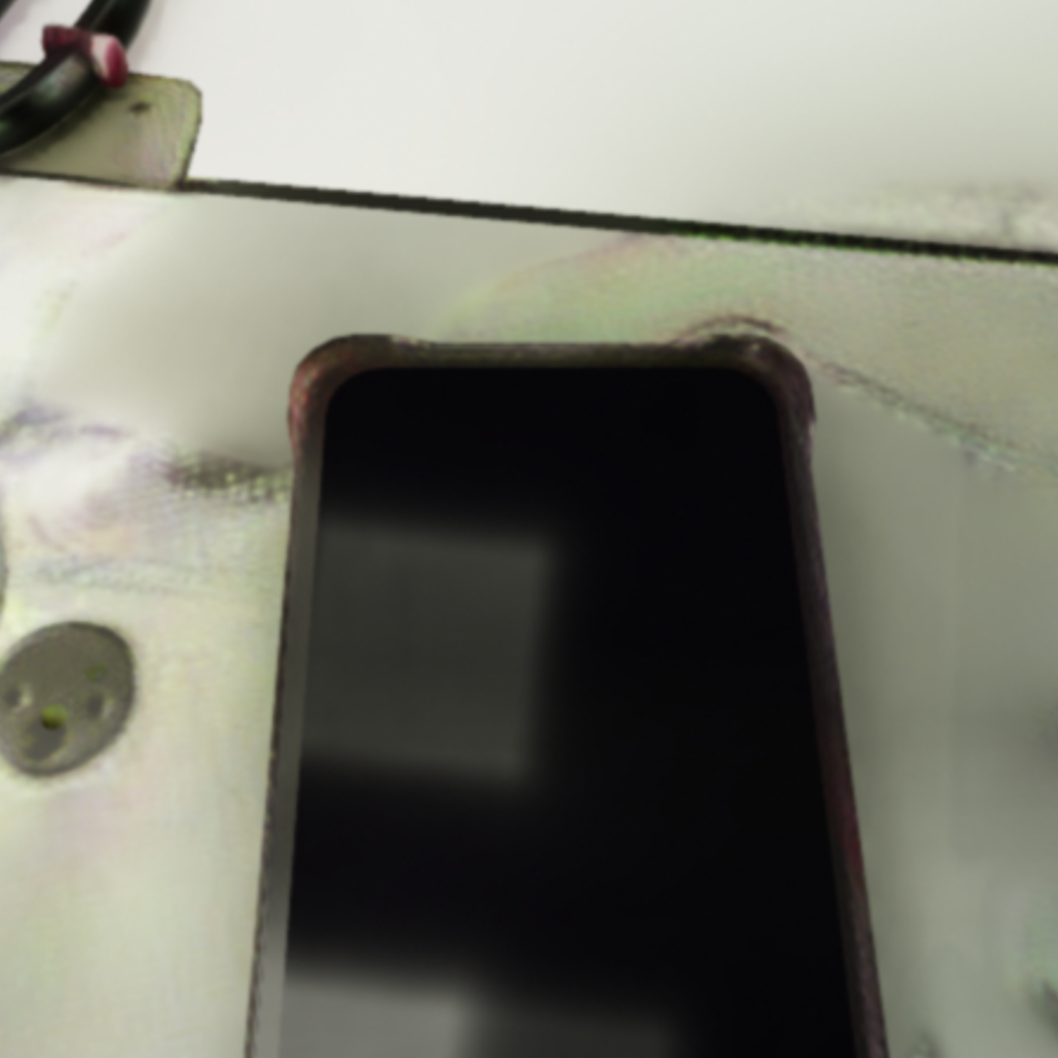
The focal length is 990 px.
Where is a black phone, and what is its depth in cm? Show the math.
Location: (658, 781)
Endpoints: (263, 818), (858, 818)
Size in pixels = 858 - 263 = 595 px
Actual size ≈ 7.8 cm
Distance from the camera = focal length × actual size / size in pixels = 990 × 7.8 / 595 = 13.0 cm
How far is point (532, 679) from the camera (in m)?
0.136
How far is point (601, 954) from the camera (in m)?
0.123
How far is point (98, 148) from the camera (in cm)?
20.4
